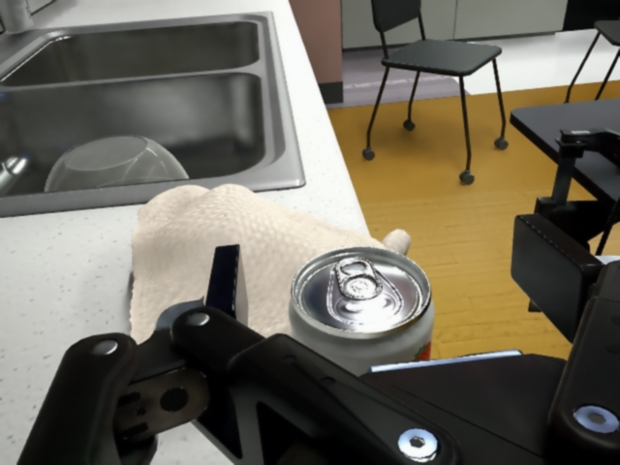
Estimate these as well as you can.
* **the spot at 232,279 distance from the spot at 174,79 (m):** 0.766
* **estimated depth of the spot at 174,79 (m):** 0.835
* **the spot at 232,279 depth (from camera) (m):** 0.135
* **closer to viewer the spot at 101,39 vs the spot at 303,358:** spot at 303,358
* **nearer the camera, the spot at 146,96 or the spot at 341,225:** spot at 341,225
